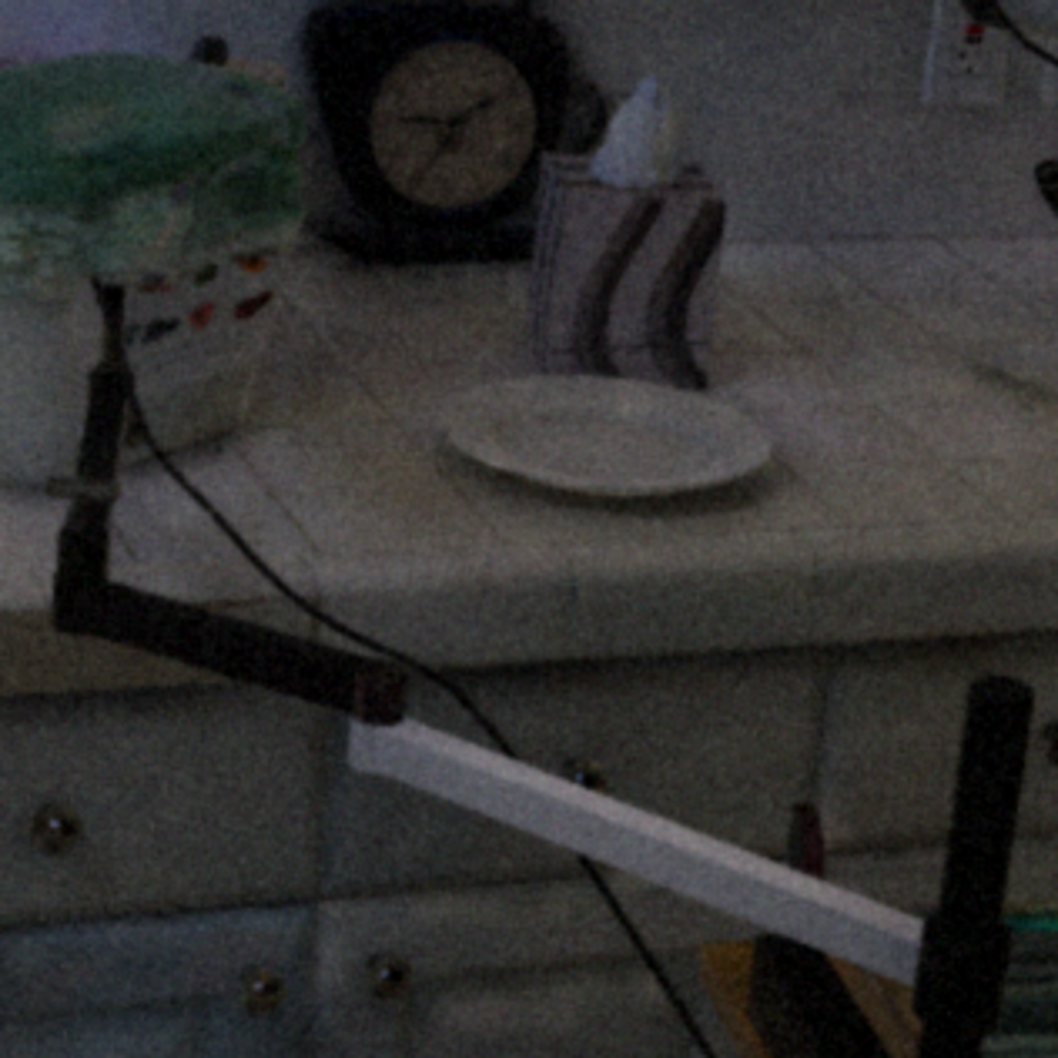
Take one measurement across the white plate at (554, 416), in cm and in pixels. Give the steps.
Physical size ≈ 20.9 cm
Opposite edges: (445, 435), (765, 435)
Size in the image = 765 - 445 = 320 px
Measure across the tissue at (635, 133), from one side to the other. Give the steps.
Physical size ≈ 5.5 cm
Opposite edges: (609, 121), (682, 154)
Size in the image = sqrt((682 - 609)^2 + (154 - 121)^2) = 80 px
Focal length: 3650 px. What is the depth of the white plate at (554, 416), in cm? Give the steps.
Distance = focal length * physical size / size in the image = 3650 * 20.9 / 320 = 238.4 cm
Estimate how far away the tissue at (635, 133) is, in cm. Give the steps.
Distance = focal length * physical size / size in the image = 3650 * 5.5 / 80 = 250.9 cm
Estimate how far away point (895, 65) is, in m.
2.791
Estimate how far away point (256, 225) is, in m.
2.204
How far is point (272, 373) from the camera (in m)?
2.414
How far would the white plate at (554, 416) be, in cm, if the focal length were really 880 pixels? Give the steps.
Distance = focal length * physical size / size in the image = 880 * 20.9 / 320 = 57.5 cm
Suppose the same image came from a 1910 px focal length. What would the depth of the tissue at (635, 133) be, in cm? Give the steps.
Distance = focal length * physical size / size in the image = 1910 * 5.5 / 80 = 131.3 cm
